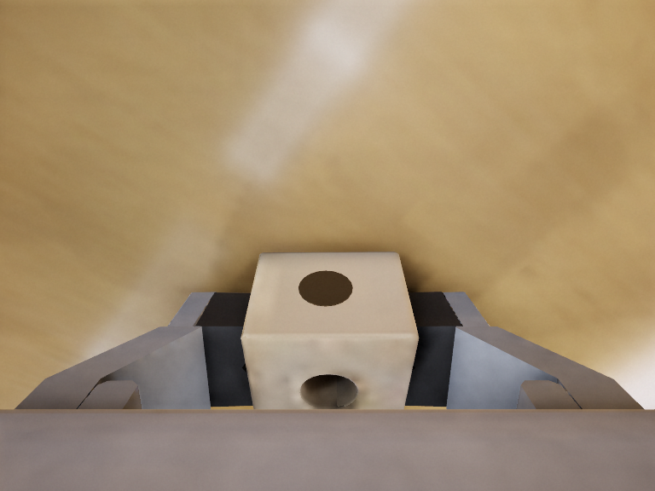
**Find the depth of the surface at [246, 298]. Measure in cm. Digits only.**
8.6

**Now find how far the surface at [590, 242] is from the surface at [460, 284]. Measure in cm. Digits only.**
2.8

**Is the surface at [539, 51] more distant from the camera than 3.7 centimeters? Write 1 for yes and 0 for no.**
1

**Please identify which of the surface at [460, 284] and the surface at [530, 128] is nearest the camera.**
surface at [530, 128]

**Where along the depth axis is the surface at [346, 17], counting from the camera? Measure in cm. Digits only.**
6.5

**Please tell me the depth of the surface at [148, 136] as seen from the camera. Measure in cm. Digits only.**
7.6

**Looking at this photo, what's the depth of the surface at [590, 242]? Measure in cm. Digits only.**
8.9

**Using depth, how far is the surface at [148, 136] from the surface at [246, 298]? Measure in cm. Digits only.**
3.6

